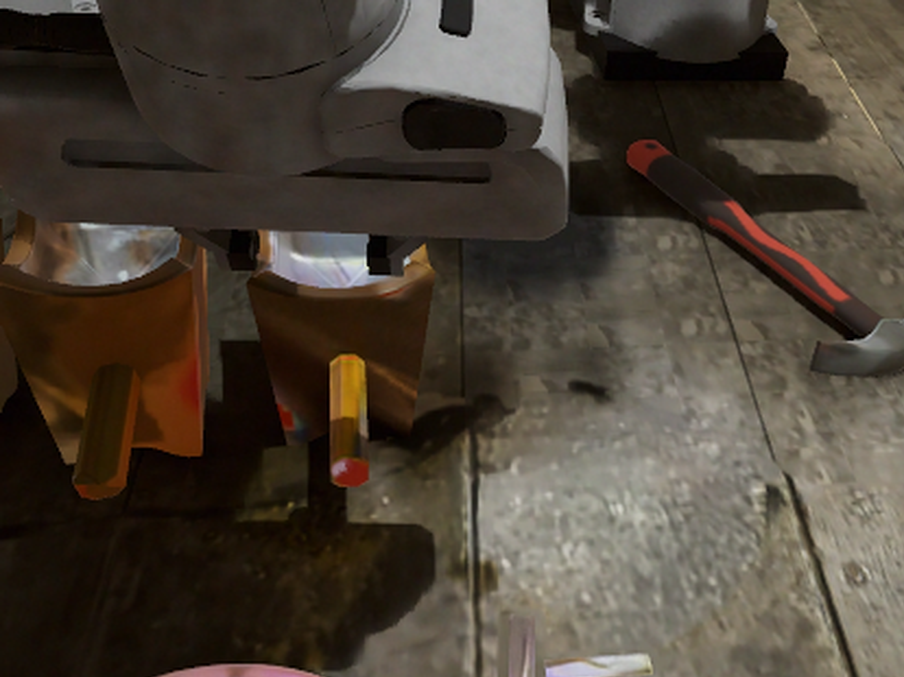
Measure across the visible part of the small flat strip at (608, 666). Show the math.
True size ≈ 4.9 cm
Edge pixels: (546, 671), (650, 664)
Size in pixels = √((650 - 546)² + (671 - 664)²) = 104 px
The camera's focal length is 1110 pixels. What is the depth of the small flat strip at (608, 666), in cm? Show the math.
Depth = focal length × true size / size in pixels = 1110 × 4.9 / 104 = 52.3 cm
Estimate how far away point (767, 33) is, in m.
1.041
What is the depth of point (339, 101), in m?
0.311
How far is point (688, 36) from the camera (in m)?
0.979
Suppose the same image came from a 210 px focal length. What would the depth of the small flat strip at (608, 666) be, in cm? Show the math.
Depth = focal length × true size / size in pixels = 210 × 4.9 / 104 = 9.9 cm
